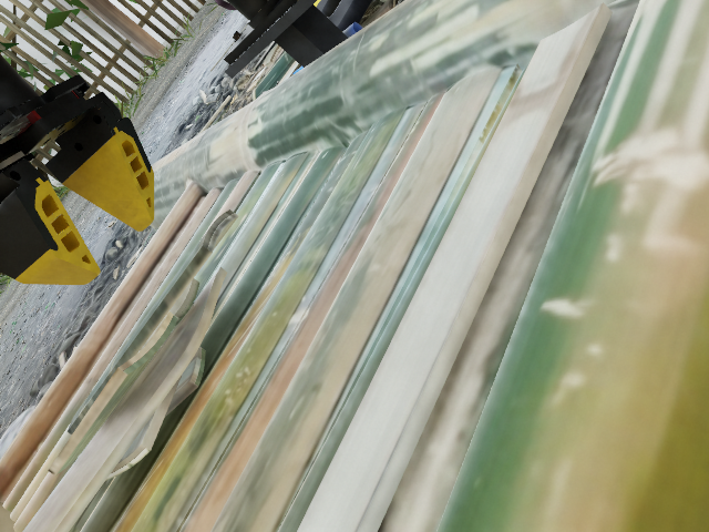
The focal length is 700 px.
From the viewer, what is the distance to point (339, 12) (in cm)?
98.9

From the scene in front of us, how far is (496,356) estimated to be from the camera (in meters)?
0.24

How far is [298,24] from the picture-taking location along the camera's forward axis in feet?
2.49

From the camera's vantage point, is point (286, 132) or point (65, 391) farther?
point (65, 391)

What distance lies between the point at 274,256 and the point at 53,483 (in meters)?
0.26

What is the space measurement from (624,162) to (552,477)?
0.10m

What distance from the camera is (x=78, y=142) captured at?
1.476ft

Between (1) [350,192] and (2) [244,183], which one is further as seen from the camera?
(2) [244,183]

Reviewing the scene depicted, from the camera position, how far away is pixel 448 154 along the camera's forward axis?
371 millimetres

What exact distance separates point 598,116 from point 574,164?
3.4 cm

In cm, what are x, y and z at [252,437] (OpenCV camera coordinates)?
(-5.1, 8.6, 35.0)

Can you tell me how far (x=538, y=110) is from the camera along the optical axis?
299 mm

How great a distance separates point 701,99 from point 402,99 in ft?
0.92

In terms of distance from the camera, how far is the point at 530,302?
212 mm

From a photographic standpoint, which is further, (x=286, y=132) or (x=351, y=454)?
(x=286, y=132)

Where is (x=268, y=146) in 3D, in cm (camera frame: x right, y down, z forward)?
(-7.9, -11.0, 64.2)

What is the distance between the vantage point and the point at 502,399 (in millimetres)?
195
